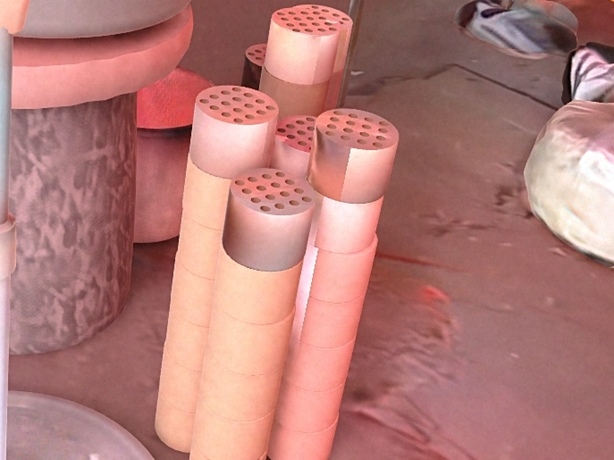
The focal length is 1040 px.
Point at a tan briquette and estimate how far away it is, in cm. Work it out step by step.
Position in the image: (231, 404)
Edge pixels: (205, 350), (284, 362)
Size in pixels = sqrt((284 - 205)^2 + (362 - 350)^2) = 80 px
Physical size ≈ 9.9 cm
Depth = focal length * physical size / size in pixels = 1040 * 9.9 / 80 = 128.7 cm
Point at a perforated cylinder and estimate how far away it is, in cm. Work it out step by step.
Position in the image: (277, 218)
Edge pixels: (258, 270), (277, 169)
Size in pixels = sqrt((277 - 258)^2 + (270 - 169)^2) = 103 px
Physical size ≈ 12.3 cm
Depth = focal length * physical size / size in pixels = 1040 * 12.3 / 103 = 124.2 cm
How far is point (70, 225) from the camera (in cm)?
147.4
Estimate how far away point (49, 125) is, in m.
1.382
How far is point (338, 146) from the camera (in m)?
1.192
